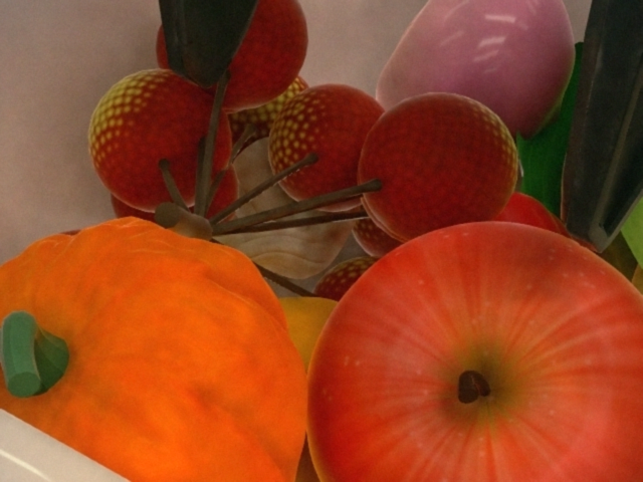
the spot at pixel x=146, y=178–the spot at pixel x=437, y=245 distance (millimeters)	96
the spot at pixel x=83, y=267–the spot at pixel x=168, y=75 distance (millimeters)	100
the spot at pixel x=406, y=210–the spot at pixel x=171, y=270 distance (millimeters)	86
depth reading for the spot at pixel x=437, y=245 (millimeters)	250
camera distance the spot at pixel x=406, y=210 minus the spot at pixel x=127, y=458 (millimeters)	90
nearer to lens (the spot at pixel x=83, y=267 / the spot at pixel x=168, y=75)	spot at pixel x=83, y=267
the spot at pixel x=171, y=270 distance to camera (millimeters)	225
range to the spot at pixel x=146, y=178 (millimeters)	317
